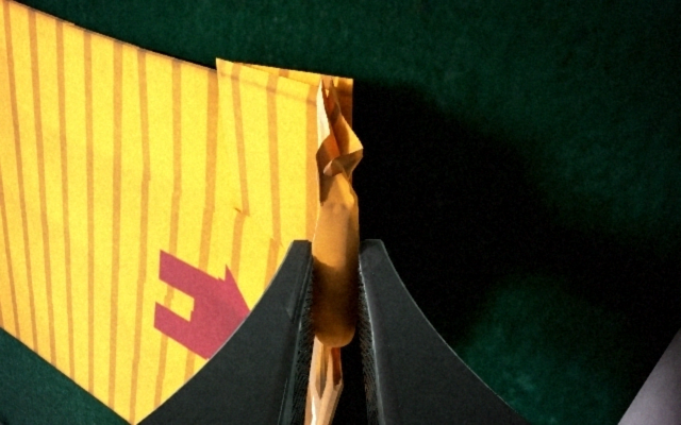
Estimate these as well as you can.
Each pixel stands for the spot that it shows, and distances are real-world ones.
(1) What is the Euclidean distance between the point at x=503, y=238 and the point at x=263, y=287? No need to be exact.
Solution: 14 cm.
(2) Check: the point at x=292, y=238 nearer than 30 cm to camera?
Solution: Yes.
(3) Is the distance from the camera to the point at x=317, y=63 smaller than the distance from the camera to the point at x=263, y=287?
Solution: Yes.
